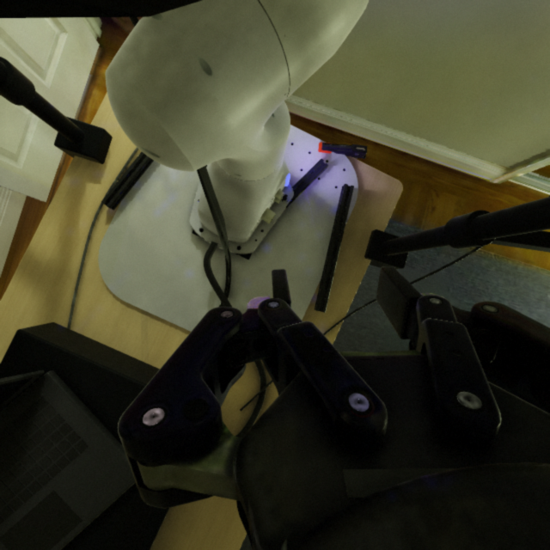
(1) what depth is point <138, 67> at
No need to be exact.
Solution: roughly 20 cm
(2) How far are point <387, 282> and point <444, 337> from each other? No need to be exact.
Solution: roughly 6 cm
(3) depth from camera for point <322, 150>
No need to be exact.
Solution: roughly 60 cm
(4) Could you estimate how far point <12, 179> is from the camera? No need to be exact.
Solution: roughly 120 cm
